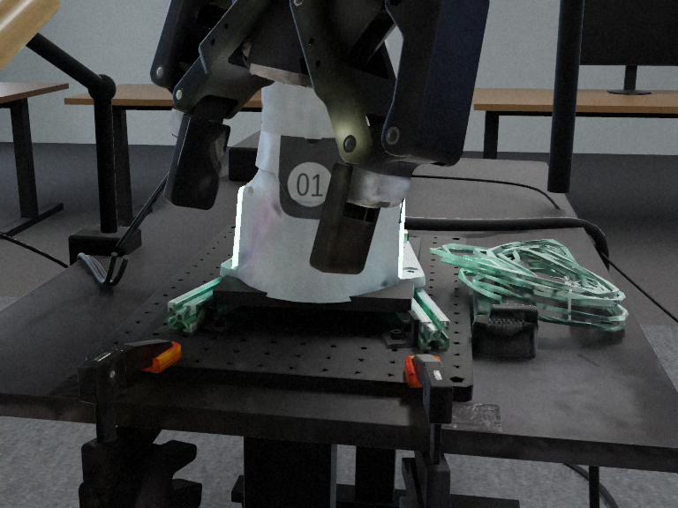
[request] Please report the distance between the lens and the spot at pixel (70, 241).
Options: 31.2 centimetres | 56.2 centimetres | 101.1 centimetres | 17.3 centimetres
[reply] 101.1 centimetres
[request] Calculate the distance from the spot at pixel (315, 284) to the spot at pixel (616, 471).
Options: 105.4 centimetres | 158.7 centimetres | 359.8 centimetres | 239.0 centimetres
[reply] 158.7 centimetres
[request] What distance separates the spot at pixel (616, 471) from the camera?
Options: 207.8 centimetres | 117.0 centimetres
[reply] 207.8 centimetres
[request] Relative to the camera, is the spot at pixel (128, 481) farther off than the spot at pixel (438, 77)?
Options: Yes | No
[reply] Yes
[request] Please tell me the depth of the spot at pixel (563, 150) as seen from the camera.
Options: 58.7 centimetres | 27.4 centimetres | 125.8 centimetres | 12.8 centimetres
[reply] 125.8 centimetres
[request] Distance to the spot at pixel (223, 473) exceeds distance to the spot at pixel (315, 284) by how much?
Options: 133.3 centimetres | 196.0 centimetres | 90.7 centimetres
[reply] 133.3 centimetres
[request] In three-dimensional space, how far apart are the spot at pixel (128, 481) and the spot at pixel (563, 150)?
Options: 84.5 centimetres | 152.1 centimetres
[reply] 84.5 centimetres
